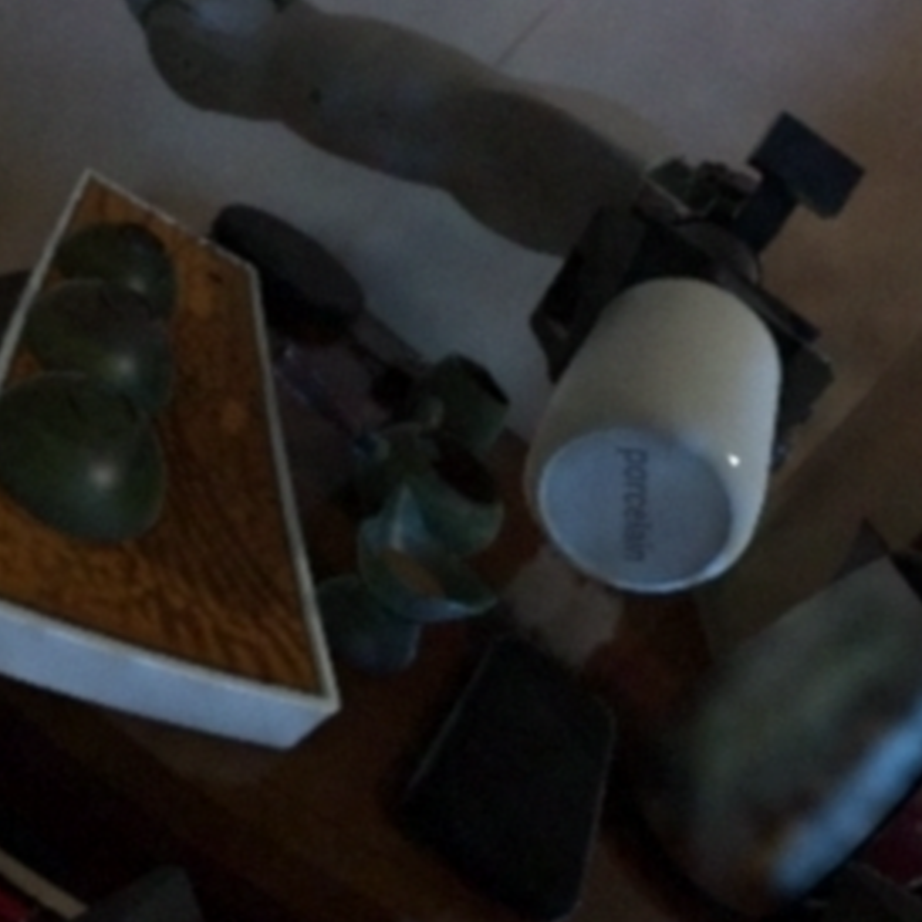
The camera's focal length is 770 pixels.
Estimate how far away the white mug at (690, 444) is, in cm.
22.8
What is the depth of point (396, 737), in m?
0.313
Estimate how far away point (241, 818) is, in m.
0.222
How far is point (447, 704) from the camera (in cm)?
36.0
